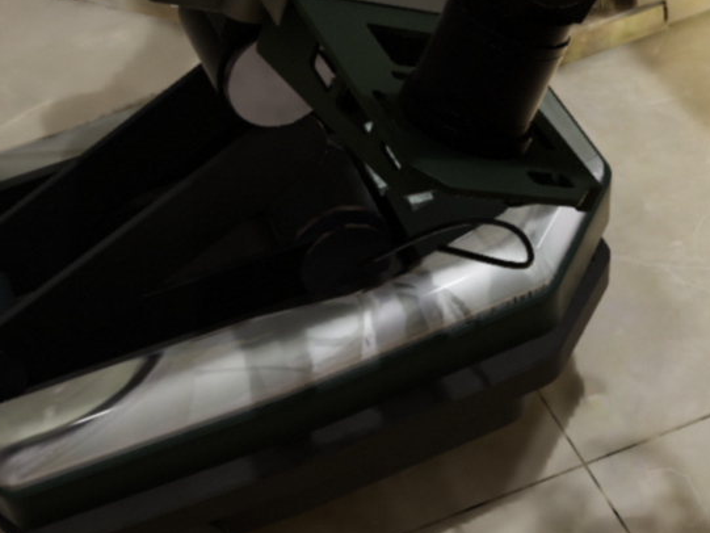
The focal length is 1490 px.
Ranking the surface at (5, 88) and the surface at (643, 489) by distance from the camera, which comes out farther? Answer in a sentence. Seen from the camera, of the surface at (5, 88) and the surface at (643, 489) the further one is the surface at (5, 88).
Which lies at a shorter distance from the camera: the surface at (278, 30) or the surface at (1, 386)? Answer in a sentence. Between the surface at (278, 30) and the surface at (1, 386), the one that comes first in depth is the surface at (278, 30).
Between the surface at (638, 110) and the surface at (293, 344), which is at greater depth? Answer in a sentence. Between the surface at (638, 110) and the surface at (293, 344), the more distant from the lens is the surface at (638, 110).
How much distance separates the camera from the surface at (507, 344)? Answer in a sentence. From the viewpoint of this photo, the surface at (507, 344) is 1.29 m away.
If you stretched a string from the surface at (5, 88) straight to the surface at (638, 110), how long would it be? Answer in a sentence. As the crow flies, the surface at (5, 88) to the surface at (638, 110) is 0.85 m.
